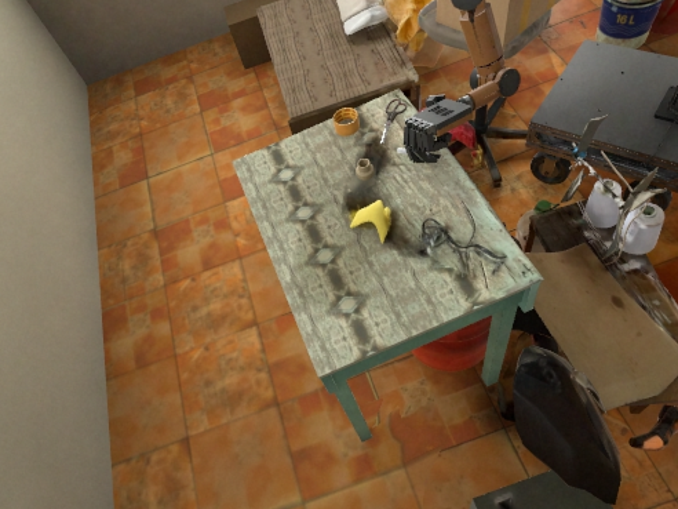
Query: Tell me how far into the scene pixel (x=538, y=168) sits, measured from the camera. I need it in m.
Result: Around 2.35 m.
Query: Find the depth of pixel (x=671, y=153). I need it in m.
Result: Around 1.84 m.
Query: What's the z-distance of pixel (x=420, y=31) from the camera? I need it in m.
Result: That's 2.61 m.
Query: What distance is pixel (x=579, y=61) from the camera at? I need it in m.
Result: Pixel (x=579, y=61) sits about 2.19 m away.
Query: In terms of distance to the camera, which is greater: pixel (x=440, y=131) or pixel (x=618, y=164)?
Result: Pixel (x=618, y=164) is farther.
Query: For this image, determine the depth of pixel (x=419, y=51). I need it in m.
Result: Close to 2.70 m.
Query: How much is the distance from pixel (x=579, y=61) to pixel (x=440, y=131)? I need it in m.
Result: Around 1.18 m.
